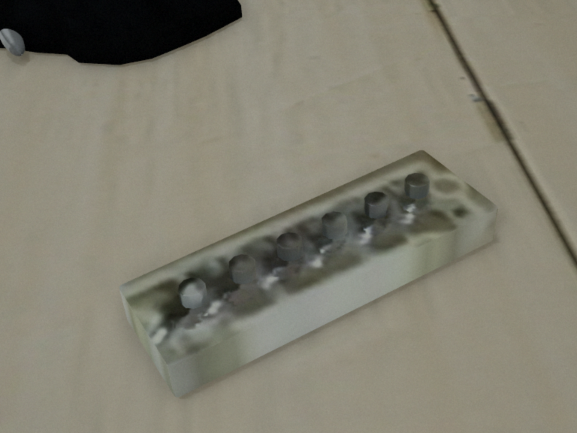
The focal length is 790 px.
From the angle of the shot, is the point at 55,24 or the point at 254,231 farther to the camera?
the point at 55,24

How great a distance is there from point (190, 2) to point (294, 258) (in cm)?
14.2

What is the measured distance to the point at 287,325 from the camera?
0.553ft

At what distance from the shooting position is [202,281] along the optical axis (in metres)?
0.17

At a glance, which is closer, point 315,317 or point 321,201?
point 315,317

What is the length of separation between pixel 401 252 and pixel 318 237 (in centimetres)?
1.9

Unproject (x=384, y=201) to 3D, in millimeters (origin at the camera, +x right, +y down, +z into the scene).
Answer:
(22, -4, 185)

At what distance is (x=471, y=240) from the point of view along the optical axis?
0.19m

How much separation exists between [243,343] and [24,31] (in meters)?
0.17

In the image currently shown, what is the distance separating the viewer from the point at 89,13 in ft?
0.89

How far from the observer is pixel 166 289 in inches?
6.80

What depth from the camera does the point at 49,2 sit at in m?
0.28

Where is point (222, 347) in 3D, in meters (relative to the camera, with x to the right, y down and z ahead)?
(-0.013, 0.027, 0.161)

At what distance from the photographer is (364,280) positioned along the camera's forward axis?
0.17m

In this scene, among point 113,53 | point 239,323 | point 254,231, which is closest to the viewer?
point 239,323

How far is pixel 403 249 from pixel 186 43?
141mm

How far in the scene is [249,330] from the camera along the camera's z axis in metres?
0.16

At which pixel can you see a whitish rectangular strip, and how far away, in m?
(209, 285), 0.173 m
